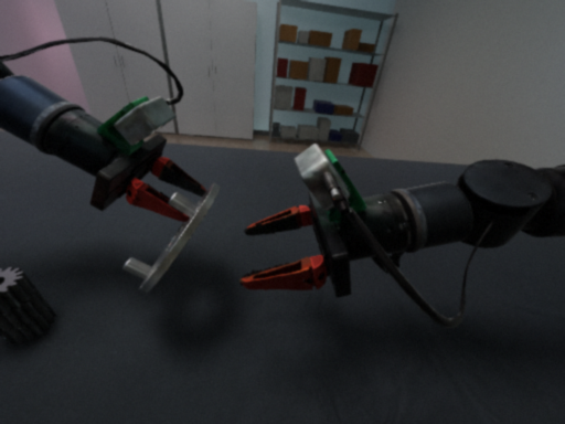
Can you tell how far pixel x=364, y=313 is from the camera, in centimeters? A rough figure will do. 33
quick q: the silver carrier plate located at x=139, y=268 under 10 centimetres from the cam? (yes/no) No.
Between pixel x=173, y=339 and pixel x=548, y=213, which is further from where the shot was taken? pixel x=173, y=339
Guess how far the silver planetary gear located at x=11, y=335 is from the lens. (in centimeters) A rough figure will do. 24
